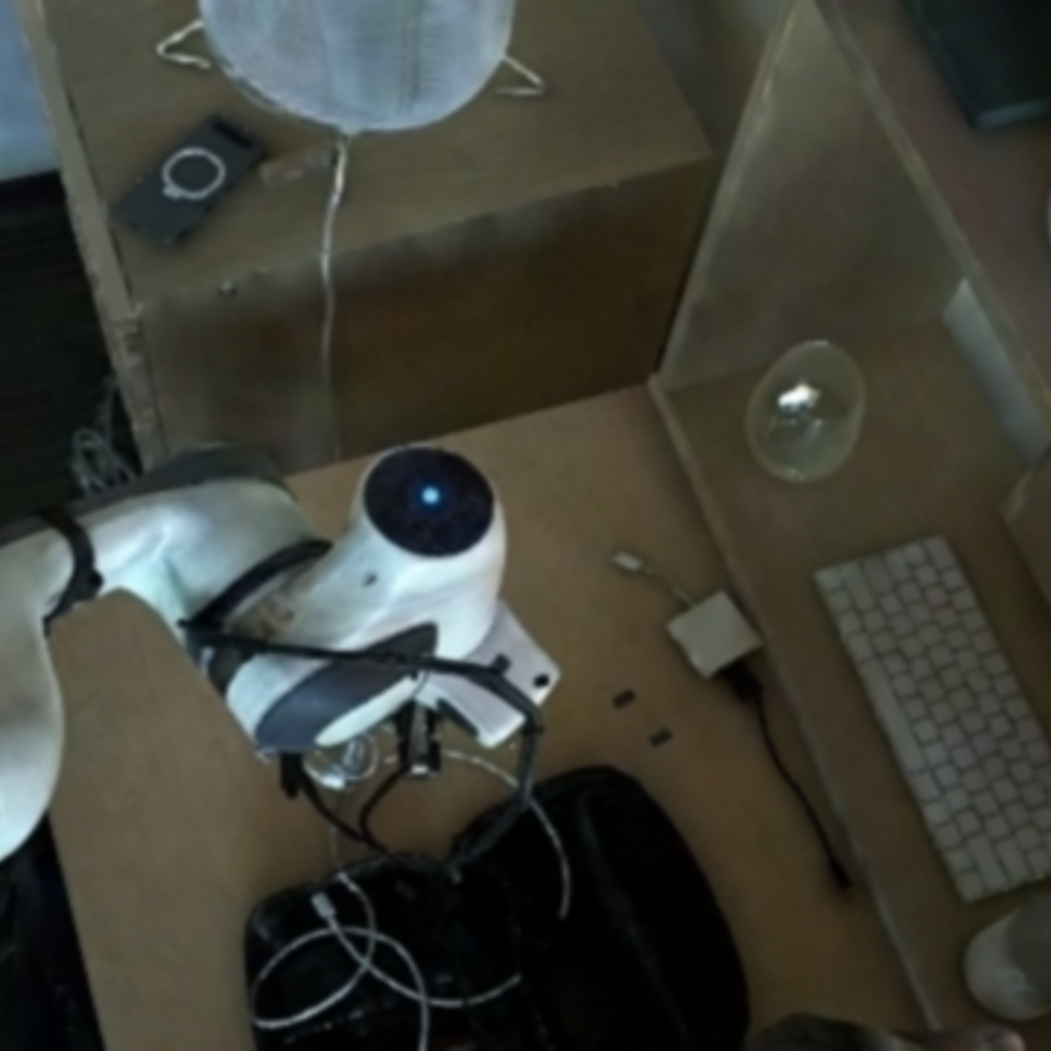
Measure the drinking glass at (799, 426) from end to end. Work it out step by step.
Real size ≈ 11.1 cm
Opposite edges: (775, 475), (839, 348)
Size in the image = √((839 − 775)² + (475 − 348)²) = 142 px
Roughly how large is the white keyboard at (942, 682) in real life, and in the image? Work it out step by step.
Real size ≈ 27.4 cm
Opposite edges: (882, 551), (1033, 881)
Size in the image = √((1033 − 882)² + (881 − 551)²) = 363 px
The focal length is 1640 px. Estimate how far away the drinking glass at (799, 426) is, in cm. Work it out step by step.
Depth = focal length × real size / size in the image = 1640 × 11.1 / 142 = 128.2 cm
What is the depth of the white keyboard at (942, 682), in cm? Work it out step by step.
Depth = focal length × real size / size in the image = 1640 × 27.4 / 363 = 123.8 cm
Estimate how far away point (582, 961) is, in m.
1.144
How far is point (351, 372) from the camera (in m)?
1.640
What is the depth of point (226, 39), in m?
1.351
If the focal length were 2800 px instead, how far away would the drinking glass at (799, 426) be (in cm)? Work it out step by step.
Depth = focal length × real size / size in the image = 2800 × 11.1 / 142 = 218.9 cm
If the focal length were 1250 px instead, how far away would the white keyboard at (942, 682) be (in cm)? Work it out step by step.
Depth = focal length × real size / size in the image = 1250 × 27.4 / 363 = 94.4 cm
